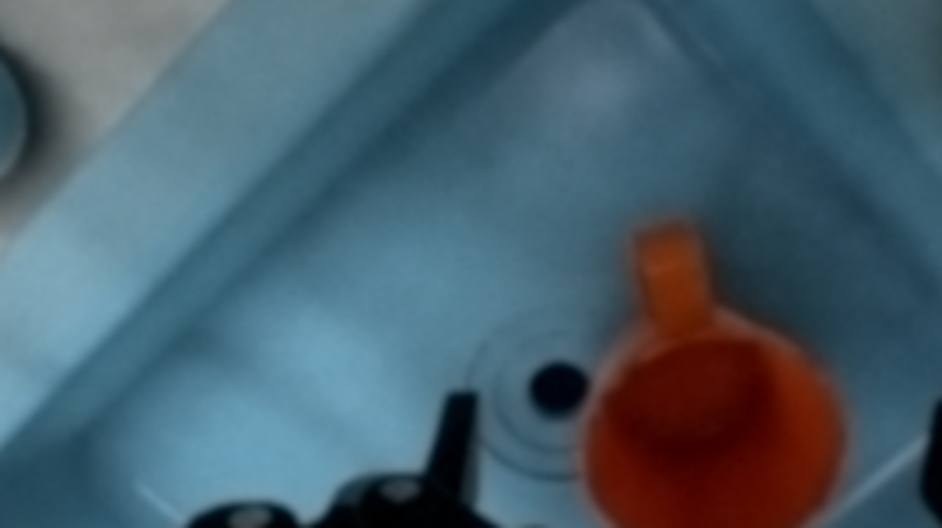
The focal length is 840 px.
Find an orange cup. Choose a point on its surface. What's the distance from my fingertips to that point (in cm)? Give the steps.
Where the fingertips would meet: pixel (694, 411), depth ≈ 17.1 cm
Orange cup: pixel (751, 410), depth ≈ 21.4 cm
Ahead = object depth - fingertip depth = 21.4 - 17.1 = 4.3 cm
Right of the fingertips ≈ 2.2 cm
Down from the fingertips ≈ 0.4 cm
Straight-line distance = √(ahead² + right² + down²) = √(4.3² + 2.2² + 0.4²) = 4.8 cm
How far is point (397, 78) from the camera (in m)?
0.16
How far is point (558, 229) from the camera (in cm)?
20.4
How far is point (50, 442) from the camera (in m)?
0.20
